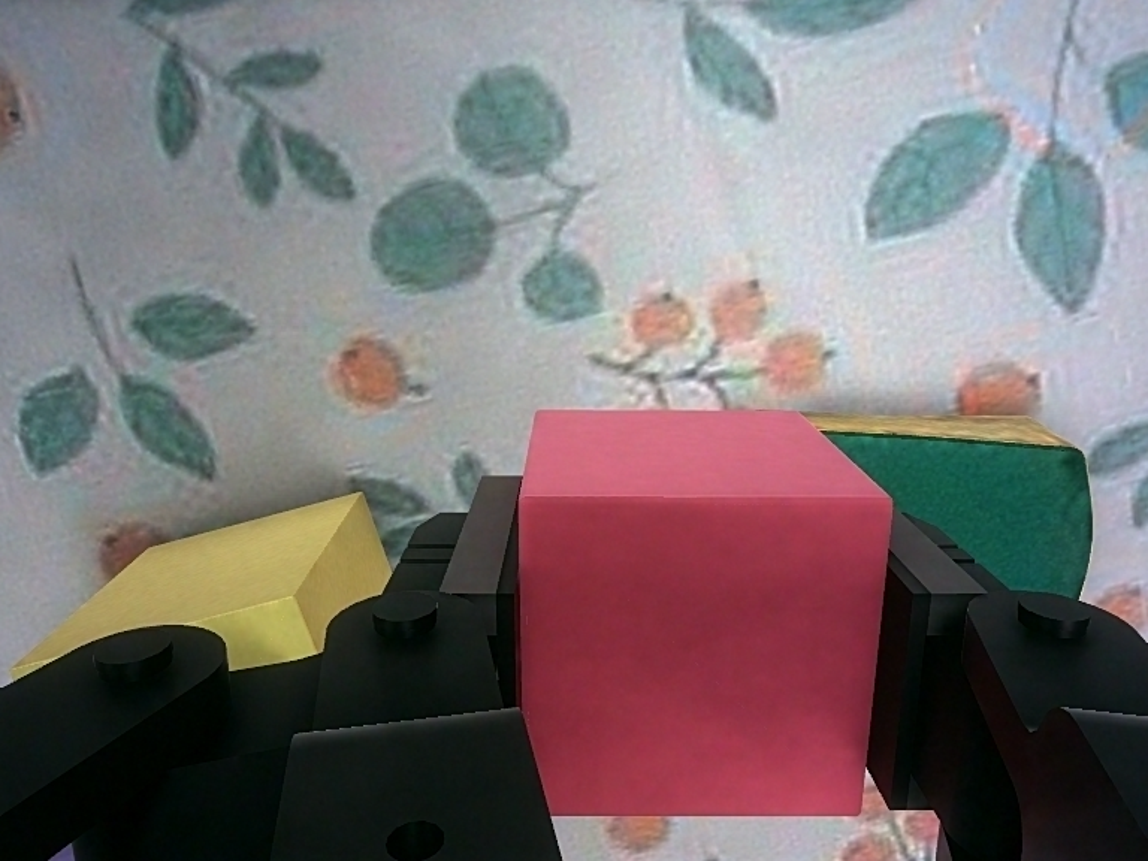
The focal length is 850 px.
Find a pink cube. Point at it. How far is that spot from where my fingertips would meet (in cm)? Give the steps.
Where the fingertips would meet: pixel (670, 565), depth ≈ 10.6 cm
Pink cube: pixel (680, 628), depth ≈ 8.1 cm
Ahead = object depth − fingertip depth = 8.1 − 10.6 = -2.5 cm
Right of the fingertips ≈ -0.2 cm
Down from the fingertips ≈ 0.2 cm
Total distance = √(ahead² + right² + down²) = √((-2.5)² + (-0.2)² + 0.2²) = 2.5 cm
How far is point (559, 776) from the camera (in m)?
0.085
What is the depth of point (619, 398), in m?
0.254
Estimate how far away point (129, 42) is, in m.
0.225
